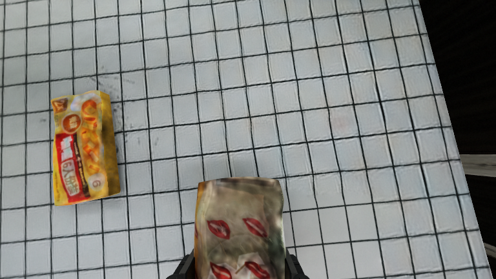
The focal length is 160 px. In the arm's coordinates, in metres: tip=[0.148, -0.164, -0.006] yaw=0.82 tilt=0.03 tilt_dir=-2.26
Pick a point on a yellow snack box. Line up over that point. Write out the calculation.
Yellow snack box: pixel (97, 157)
Going straight down, the gripper lands at: (243, 229)
Offset right in the image ≈ -0.195 m
Offset up in the image ≈ 0.101 m
Image right, in the arm's axes = (cos(yaw), sin(yaw)) = (cos(0.82), sin(0.82)) = (0.682, 0.731)
Image up, in the arm's axes = (-sin(yaw), cos(yaw)) = (-0.731, 0.682)
Move = offset right × image right + offset up × image up = -0.195 × (0.682, 0.731) + 0.101 × (-0.731, 0.682) = (-0.207, -0.074) m
Goal = tip + move = (0.148, -0.164) + (-0.207, -0.074) = (-0.059, -0.238) m
Distance to move = √((-0.207)² + (-0.074)²) = 0.220 m
Lined up to begin with (within 0.02 m)? 0.220 ≥ 0.02, so no
